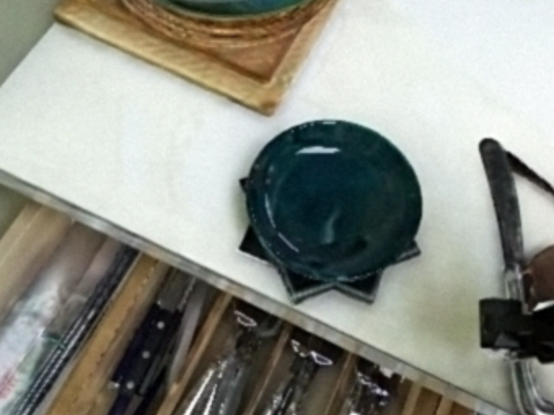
Q: What's the distance to the spoon @ (243, 316) from the camera position? Answer in inches. Tell me briefly.
A: 26.1 in from the camera.
Q: Where along the depth axis is the wooden board @ (310, 33), counting from the camera? Answer in inches. Tell me briefly.
A: About 22.7 in.
Q: Which is closer to where the photo was taken from, the surface at (230, 350) or the dark green plate @ (354, 223)? Answer in a sentence.
A: The dark green plate @ (354, 223) is in front.
Q: Camera distance of the long metal utensil @ (507, 209)? Answer in inches. Answer in a sentence.
A: The camera is 20.6 in from the long metal utensil @ (507, 209).
